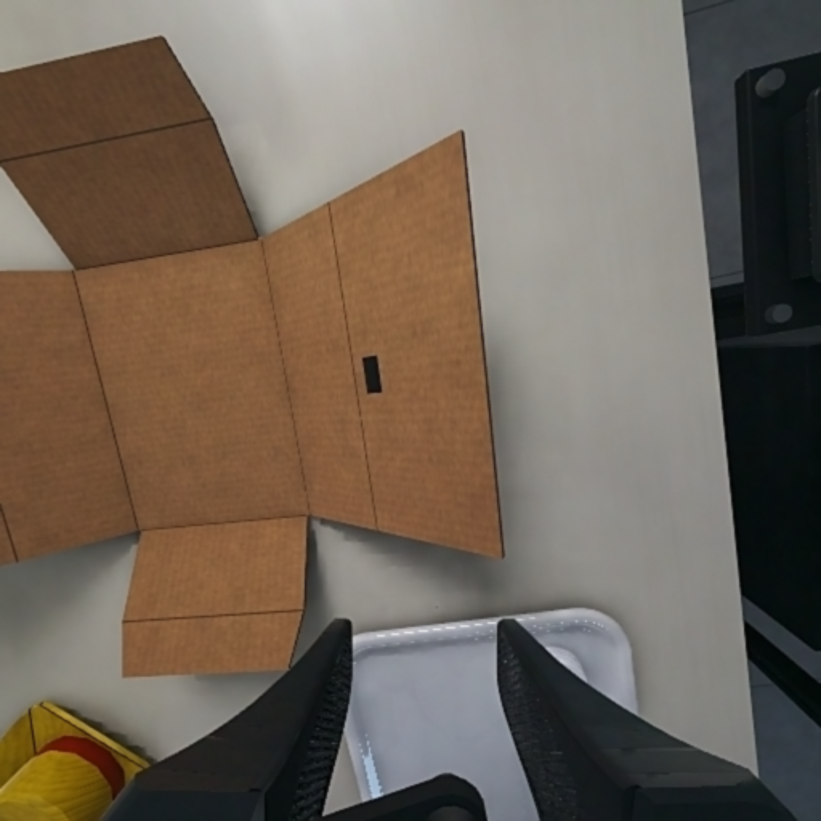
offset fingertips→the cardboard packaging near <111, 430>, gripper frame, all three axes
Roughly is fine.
0.20 m left, then 0.07 m up, then 0.11 m forward
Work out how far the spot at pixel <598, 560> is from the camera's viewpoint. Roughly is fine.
Approx. 0.22 m
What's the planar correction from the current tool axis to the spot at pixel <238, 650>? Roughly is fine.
0.11 m left, then 0.06 m down
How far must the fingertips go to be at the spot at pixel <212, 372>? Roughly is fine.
Approx. 0.20 m
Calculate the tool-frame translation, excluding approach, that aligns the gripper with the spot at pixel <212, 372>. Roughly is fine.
0.13 m left, then 0.10 m up
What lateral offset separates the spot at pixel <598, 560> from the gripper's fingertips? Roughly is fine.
0.12 m right
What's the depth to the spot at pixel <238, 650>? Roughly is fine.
Approx. 0.20 m
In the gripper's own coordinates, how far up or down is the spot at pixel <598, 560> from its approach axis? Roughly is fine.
0.02 m down
